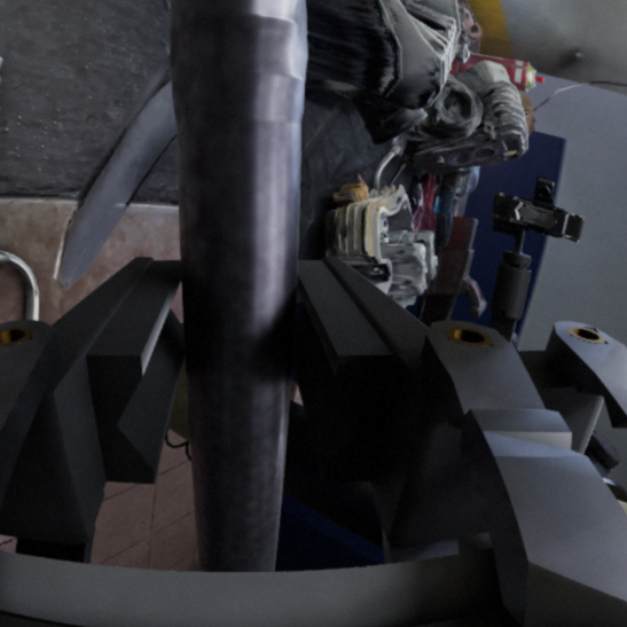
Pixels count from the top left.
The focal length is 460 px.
Pick the farther one: the steel ball peen hammer at x=238, y=318 or the spot at pixel x=596, y=366. Answer: The steel ball peen hammer at x=238, y=318.
Need depth of the spot at pixel x=164, y=399 from the camera. Give it in cm. Answer: 7.7 centimetres.
Is the spot at pixel x=413, y=166 nearer the camera than the spot at pixel x=440, y=257 is? Answer yes or no. Answer: Yes.
Need the farther of the spot at pixel x=441, y=213 and the spot at pixel x=577, y=15 from the camera. Answer: The spot at pixel x=441, y=213.
